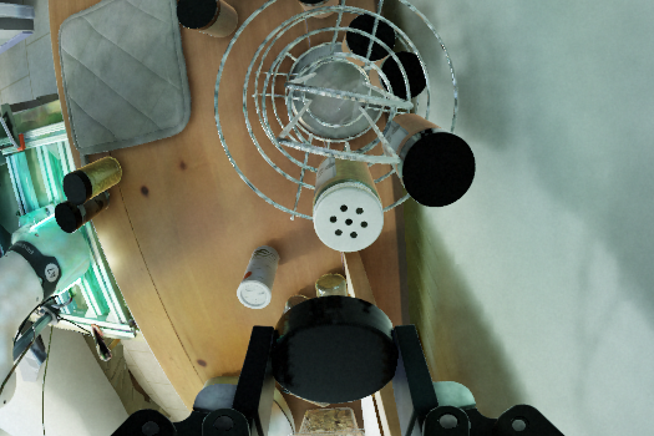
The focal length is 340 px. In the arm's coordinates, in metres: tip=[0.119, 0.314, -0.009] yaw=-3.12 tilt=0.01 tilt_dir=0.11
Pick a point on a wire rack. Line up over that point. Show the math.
Wire rack: at (324, 92)
Spot straight below the gripper: (331, 239)
Error right in the picture ≈ -0.004 m
Error up in the picture ≈ 0.084 m
Picture right, in the arm's axes = (cos(yaw), sin(yaw)) = (cos(-3.12), sin(-3.12)) = (-1.000, -0.022)
Picture up, in the arm's axes = (-sin(yaw), cos(yaw)) = (0.022, -1.000)
Move = error right · picture right + error up · picture up = -0.004 · (-1.000, -0.022) + 0.084 · (0.022, -1.000) = (0.006, -0.084) m
New position = tip + move = (0.119, 0.314) + (0.006, -0.084) = (0.125, 0.230) m
Length of the move = √(0.006² + (-0.084)²) = 0.084 m
Lined up already (within 0.02 m)? 0.084 ≥ 0.02, so no
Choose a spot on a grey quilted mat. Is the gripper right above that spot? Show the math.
Grey quilted mat: at (125, 62)
Spot straight below the gripper: (331, 239)
Error right in the picture ≈ -0.271 m
Error up in the picture ≈ 0.128 m
Picture right, in the arm's axes = (cos(yaw), sin(yaw)) = (cos(-3.12), sin(-3.12)) = (-1.000, -0.022)
Picture up, in the arm's axes = (-sin(yaw), cos(yaw)) = (0.022, -1.000)
Move = error right · picture right + error up · picture up = -0.271 · (-1.000, -0.022) + 0.128 · (0.022, -1.000) = (0.274, -0.122) m
New position = tip + move = (0.119, 0.314) + (0.274, -0.122) = (0.393, 0.192) m
Length of the move = √(0.274² + (-0.122)²) = 0.300 m
Lined up (within 0.02 m)? 0.300 ≥ 0.02, so no
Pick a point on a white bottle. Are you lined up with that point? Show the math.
White bottle: at (252, 289)
Spot straight below the gripper: (331, 239)
Error right in the picture ≈ -0.091 m
Error up in the picture ≈ -0.147 m
Picture right, in the arm's axes = (cos(yaw), sin(yaw)) = (cos(-3.12), sin(-3.12)) = (-1.000, -0.022)
Picture up, in the arm's axes = (-sin(yaw), cos(yaw)) = (0.022, -1.000)
Move = error right · picture right + error up · picture up = -0.091 · (-1.000, -0.022) + (-0.147) · (0.022, -1.000) = (0.088, 0.149) m
New position = tip + move = (0.119, 0.314) + (0.088, 0.149) = (0.207, 0.463) m
Length of the move = √(0.088² + 0.149²) = 0.173 m
Lined up (within 0.02 m)? 0.173 ≥ 0.02, so no
